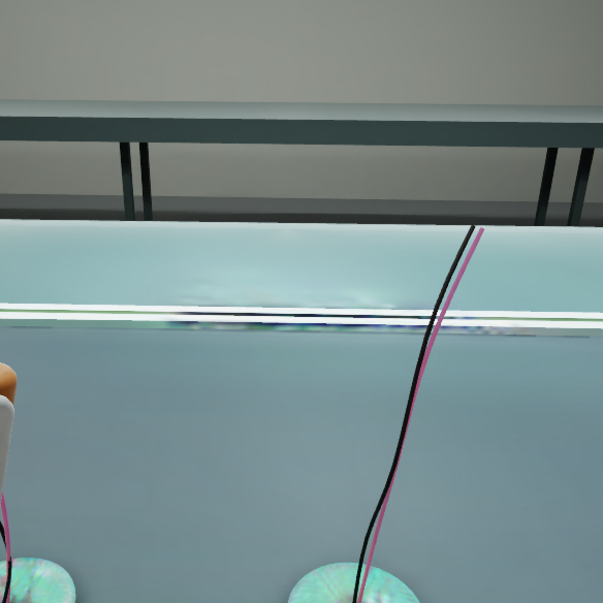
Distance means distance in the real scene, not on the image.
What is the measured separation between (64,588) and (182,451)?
119 mm

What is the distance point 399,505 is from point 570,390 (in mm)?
201

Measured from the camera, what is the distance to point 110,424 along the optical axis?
0.403 metres

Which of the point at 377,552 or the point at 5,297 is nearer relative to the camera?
the point at 377,552

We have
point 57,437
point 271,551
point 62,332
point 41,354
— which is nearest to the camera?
point 271,551

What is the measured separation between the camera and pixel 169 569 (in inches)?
11.42

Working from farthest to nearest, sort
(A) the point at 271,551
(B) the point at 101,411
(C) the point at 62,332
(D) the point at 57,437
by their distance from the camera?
(C) the point at 62,332 → (B) the point at 101,411 → (D) the point at 57,437 → (A) the point at 271,551

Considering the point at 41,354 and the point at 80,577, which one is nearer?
the point at 80,577

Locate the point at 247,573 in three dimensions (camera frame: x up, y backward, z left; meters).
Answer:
(-0.129, -0.290, 0.026)

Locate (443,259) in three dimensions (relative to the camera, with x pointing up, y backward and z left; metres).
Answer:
(0.051, -0.761, -0.172)

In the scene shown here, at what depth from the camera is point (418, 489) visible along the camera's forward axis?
355 mm

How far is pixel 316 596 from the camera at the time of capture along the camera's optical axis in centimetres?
27.3

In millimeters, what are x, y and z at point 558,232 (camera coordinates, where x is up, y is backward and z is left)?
(97, -897, -362)

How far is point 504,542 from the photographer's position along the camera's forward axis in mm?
318

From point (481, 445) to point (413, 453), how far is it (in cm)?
4.6

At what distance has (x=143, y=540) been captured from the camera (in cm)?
30.7

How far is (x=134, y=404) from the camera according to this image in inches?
16.89

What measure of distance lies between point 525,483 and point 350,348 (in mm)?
196

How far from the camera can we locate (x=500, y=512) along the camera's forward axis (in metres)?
0.340

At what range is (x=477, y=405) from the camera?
0.446 meters

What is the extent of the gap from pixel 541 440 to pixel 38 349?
1.282 ft

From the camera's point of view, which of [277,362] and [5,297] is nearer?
[277,362]
